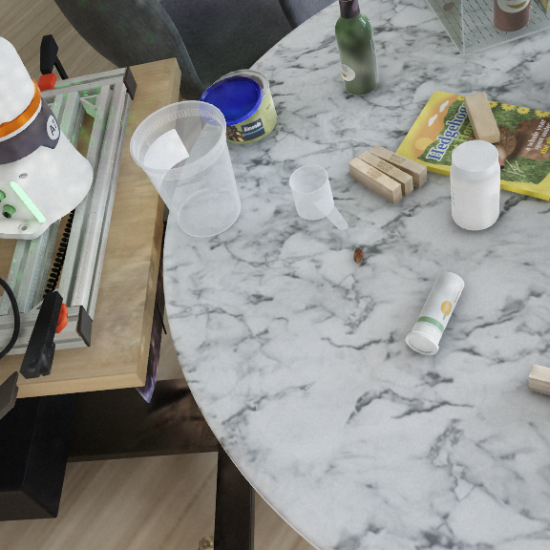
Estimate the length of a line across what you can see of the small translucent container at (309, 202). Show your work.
True size ≈ 4.7 cm
Opposite edges: (296, 208), (332, 194)
Apparent size = sqrt((332 - 296)^2 + (208 - 194)^2) = 39 px
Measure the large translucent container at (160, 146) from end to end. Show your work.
True size ≈ 16.4 cm
Opposite edges: (172, 104), (196, 236)
Apparent size = sqrt((196 - 172)^2 + (236 - 104)^2) = 134 px
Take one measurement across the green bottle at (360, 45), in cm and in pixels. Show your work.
True size ≈ 4.7 cm
Opposite edges: (338, 49), (374, 43)
Apparent size = sqrt((374 - 338)^2 + (49 - 43)^2) = 36 px
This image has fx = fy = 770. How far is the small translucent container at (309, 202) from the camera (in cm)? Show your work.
Depth = focal length * true size / apparent size = 770 * 4.7 / 39 = 92.8 cm
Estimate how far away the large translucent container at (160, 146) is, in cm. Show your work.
Depth = focal length * true size / apparent size = 770 * 16.4 / 134 = 94.2 cm
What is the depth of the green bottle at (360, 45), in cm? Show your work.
Depth = focal length * true size / apparent size = 770 * 4.7 / 36 = 100.5 cm
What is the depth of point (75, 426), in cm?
162.4
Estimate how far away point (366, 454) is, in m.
0.742
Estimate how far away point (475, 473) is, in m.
0.704
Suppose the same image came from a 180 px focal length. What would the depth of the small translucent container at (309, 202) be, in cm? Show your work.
Depth = focal length * true size / apparent size = 180 * 4.7 / 39 = 21.7 cm
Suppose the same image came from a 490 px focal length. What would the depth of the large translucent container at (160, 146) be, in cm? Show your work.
Depth = focal length * true size / apparent size = 490 * 16.4 / 134 = 60.0 cm
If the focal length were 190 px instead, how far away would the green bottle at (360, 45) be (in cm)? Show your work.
Depth = focal length * true size / apparent size = 190 * 4.7 / 36 = 24.8 cm
